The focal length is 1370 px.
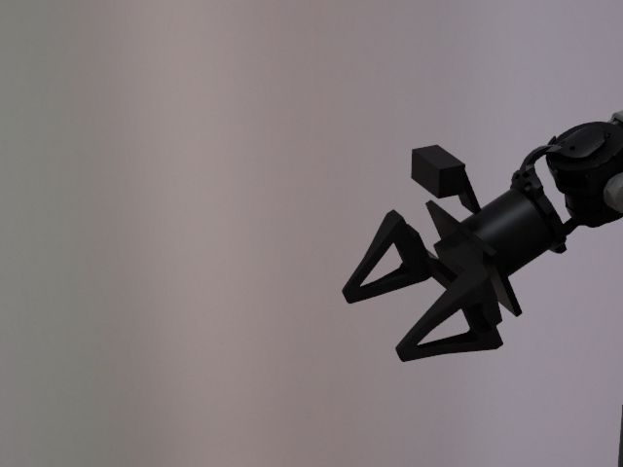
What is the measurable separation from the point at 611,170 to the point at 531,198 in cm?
6.5

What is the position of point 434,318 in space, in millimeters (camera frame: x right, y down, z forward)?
(92, 63, 1018)

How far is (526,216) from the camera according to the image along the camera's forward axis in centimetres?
106.1

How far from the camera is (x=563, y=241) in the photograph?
1.080 m

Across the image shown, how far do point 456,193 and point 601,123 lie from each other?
0.158 m

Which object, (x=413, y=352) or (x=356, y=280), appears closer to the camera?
(x=413, y=352)

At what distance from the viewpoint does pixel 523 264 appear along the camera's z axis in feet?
3.524

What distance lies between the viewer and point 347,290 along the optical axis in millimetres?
1099

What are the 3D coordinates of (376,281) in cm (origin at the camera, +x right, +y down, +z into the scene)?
(5.3, 3.9, 111.6)

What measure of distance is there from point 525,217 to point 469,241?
2.00 inches

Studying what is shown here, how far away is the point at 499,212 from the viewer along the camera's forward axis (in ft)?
3.497

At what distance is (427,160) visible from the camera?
1.021 metres

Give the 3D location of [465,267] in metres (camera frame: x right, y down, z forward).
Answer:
(0.116, 0.025, 1.025)

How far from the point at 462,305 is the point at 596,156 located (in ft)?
0.552

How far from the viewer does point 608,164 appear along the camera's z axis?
1.058 m

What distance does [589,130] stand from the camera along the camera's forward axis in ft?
3.552

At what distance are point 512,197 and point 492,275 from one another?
68 millimetres

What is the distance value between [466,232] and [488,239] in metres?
0.018

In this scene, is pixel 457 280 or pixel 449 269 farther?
pixel 449 269

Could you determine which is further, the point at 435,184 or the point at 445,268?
the point at 445,268

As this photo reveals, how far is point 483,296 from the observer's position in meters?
1.011
